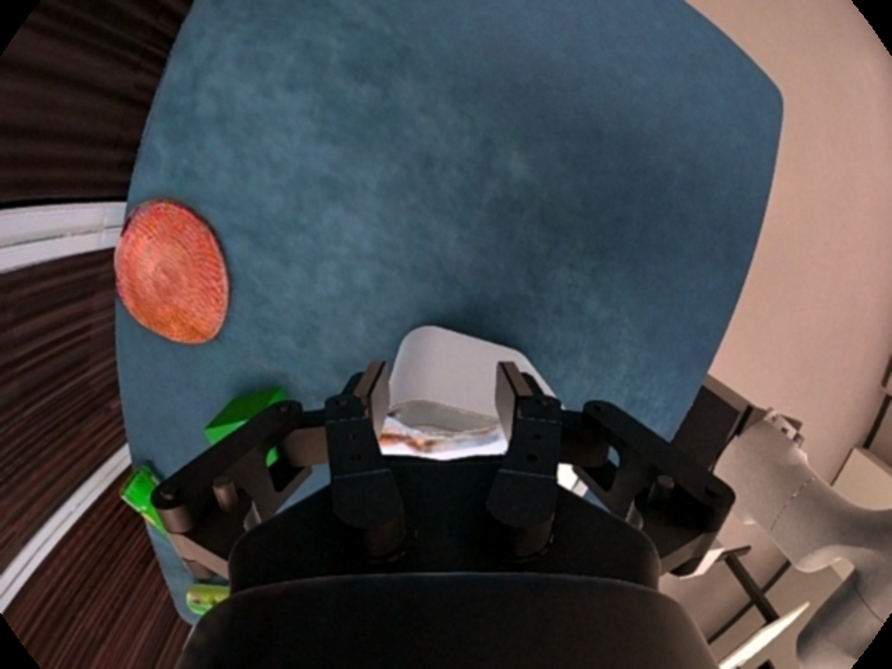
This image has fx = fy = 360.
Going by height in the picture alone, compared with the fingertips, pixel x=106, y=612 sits lower.
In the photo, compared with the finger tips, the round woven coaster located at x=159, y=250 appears higher.
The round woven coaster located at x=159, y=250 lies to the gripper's left.
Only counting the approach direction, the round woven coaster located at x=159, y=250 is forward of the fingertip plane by 17.2 cm.
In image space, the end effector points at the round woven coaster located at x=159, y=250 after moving up.
